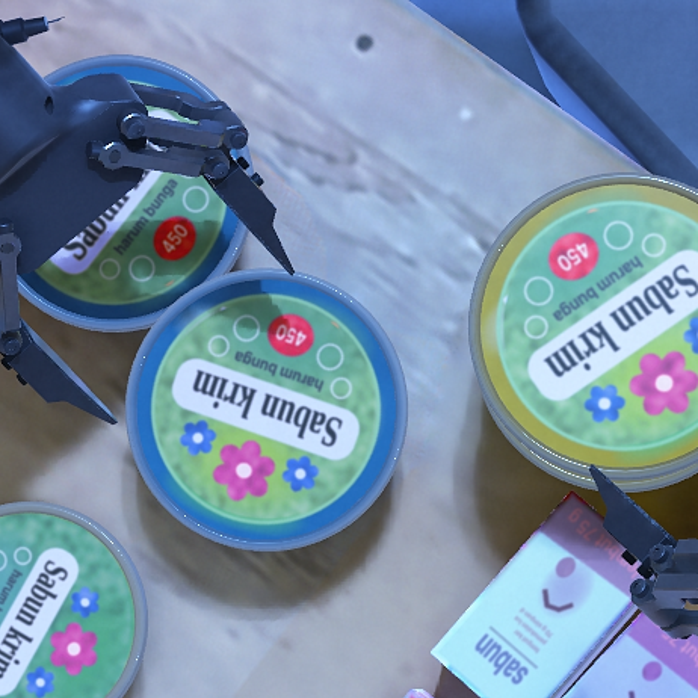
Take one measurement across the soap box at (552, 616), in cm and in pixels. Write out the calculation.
Physical span ≈ 4.8 cm
Edges: (500, 571), (594, 652)
Span in the image = √((594 - 500)² + (652 - 571)²) = 124 px
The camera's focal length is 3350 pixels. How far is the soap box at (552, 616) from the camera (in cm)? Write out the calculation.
Depth = focal length × physical span / span in the image = 3350 × 4.8 / 124 = 129.7 cm
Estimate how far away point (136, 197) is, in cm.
136.5
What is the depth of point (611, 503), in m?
1.128
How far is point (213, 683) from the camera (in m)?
1.400
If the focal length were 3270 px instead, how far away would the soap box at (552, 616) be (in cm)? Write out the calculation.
Depth = focal length × physical span / span in the image = 3270 × 4.8 / 124 = 126.6 cm
